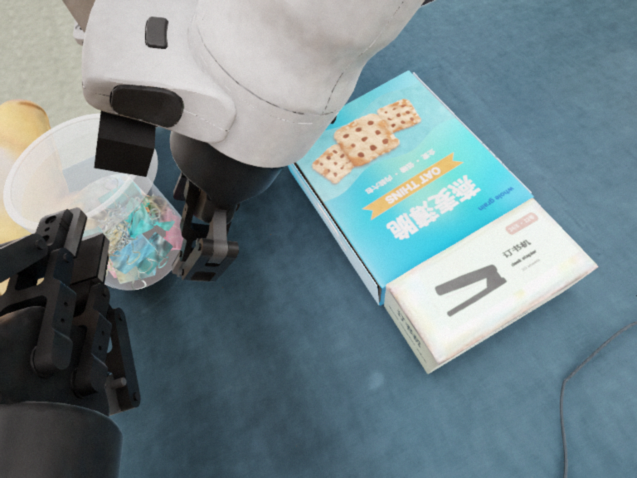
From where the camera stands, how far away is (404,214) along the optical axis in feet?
0.999

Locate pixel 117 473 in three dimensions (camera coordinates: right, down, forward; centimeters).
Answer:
(-8.1, 9.5, 16.2)

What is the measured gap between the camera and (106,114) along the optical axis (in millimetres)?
195

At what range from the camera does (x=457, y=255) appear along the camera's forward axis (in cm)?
28.1

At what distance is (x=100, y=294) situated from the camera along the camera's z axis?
0.231 metres

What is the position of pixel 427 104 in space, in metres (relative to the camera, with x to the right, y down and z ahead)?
(0.094, -0.115, 0.345)

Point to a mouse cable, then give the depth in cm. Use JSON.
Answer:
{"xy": [561, 425], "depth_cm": 27.7}

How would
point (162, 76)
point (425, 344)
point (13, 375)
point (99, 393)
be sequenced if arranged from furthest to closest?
point (425, 344) > point (99, 393) > point (162, 76) > point (13, 375)

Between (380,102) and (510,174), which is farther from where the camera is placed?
(380,102)

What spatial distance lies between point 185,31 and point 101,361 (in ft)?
0.559

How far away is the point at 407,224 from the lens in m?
0.301

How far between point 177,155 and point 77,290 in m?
0.098

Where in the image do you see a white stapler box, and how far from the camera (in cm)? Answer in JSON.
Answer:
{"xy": [535, 258], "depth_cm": 27.2}

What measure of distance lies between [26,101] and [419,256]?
352mm

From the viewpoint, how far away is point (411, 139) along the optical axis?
1.089ft

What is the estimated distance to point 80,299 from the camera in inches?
8.99

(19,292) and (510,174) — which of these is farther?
(510,174)

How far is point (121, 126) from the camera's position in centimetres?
19.6

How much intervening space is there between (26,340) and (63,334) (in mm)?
16
